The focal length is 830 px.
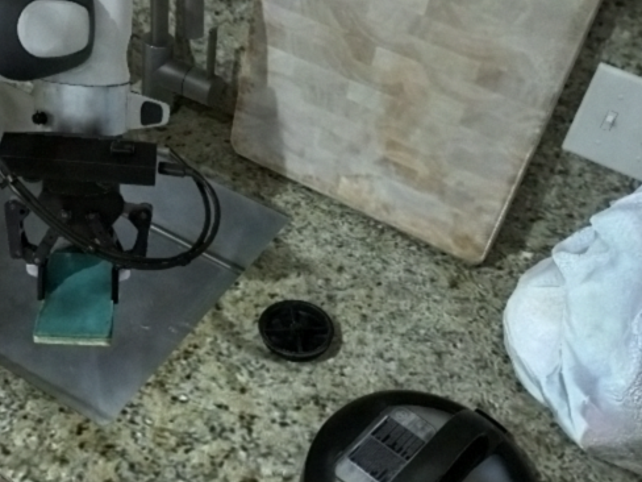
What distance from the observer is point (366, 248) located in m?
1.035

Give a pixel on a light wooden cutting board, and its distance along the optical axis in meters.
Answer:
[421,49], 0.931 meters

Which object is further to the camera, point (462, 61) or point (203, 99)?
point (203, 99)

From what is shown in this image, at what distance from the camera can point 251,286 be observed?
3.140ft

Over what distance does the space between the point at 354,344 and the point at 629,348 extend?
11.11 inches

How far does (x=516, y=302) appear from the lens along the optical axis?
0.919 meters

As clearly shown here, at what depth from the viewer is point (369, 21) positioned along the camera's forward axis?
944 millimetres

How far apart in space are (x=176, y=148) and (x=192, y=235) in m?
0.138

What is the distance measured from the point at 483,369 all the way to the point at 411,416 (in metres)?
0.155

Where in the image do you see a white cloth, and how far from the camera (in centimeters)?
(612, 360), 81.1 centimeters

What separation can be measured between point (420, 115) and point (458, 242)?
0.167m

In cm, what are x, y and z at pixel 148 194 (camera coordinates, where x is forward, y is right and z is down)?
(118.7, -25.0, -6.8)

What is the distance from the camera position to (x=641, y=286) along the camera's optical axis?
31.70 inches

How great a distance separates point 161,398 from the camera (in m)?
0.826

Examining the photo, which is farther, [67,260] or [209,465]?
[67,260]

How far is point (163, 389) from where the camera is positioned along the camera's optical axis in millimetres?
835

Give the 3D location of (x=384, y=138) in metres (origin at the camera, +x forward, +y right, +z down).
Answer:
(1.005, 0.076, -0.122)

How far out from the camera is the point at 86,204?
792 millimetres

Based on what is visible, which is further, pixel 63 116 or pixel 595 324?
pixel 595 324

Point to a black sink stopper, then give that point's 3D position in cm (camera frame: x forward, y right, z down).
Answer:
(290, 321), at (91.7, -3.5, 9.0)
